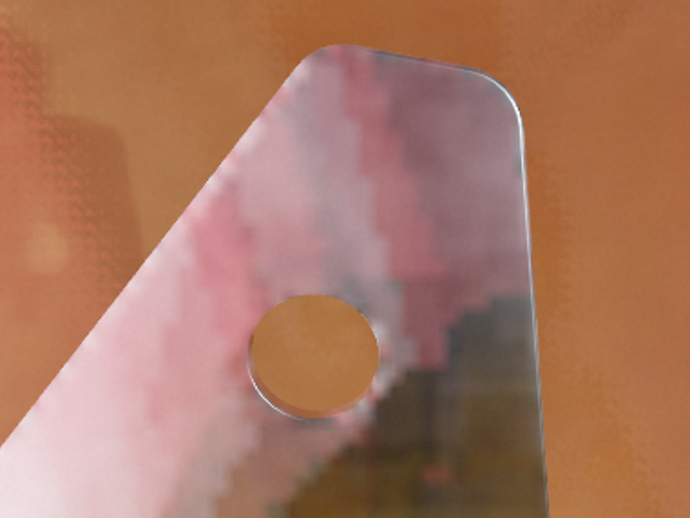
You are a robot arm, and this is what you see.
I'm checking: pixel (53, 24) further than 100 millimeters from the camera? Yes
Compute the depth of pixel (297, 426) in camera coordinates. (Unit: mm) Maybe 70 millimeters.
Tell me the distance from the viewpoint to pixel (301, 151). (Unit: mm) Pixel (301, 151) sits about 65 millimeters away.
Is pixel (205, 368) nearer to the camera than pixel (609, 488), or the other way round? Should be pixel (205, 368).
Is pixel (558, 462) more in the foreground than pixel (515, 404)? No
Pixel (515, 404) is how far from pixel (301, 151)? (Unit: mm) About 24 millimeters apart.
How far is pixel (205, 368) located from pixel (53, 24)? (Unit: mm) roughly 108 millimeters
